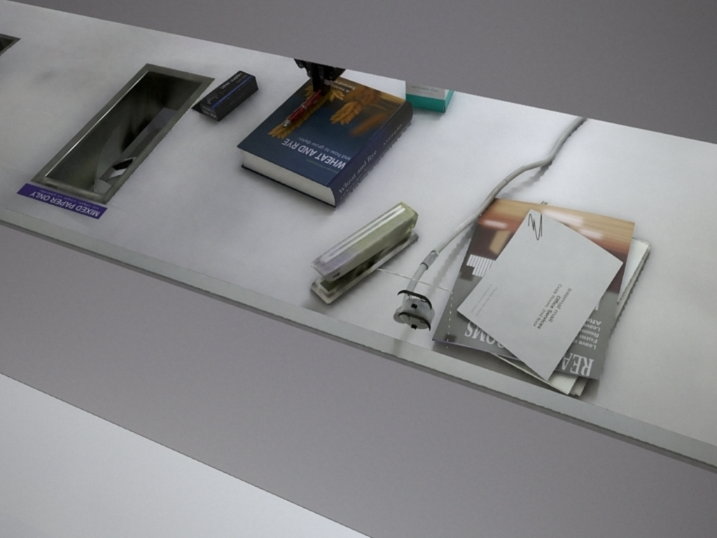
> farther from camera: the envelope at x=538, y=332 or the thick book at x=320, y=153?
the thick book
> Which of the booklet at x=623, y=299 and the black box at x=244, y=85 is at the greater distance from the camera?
the black box
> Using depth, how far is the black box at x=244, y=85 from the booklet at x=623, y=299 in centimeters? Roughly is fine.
about 74 cm
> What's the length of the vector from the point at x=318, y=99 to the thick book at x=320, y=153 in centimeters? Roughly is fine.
about 13 cm
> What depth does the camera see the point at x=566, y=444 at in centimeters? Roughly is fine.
about 67 cm
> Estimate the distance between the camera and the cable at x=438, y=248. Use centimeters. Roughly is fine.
about 82 cm
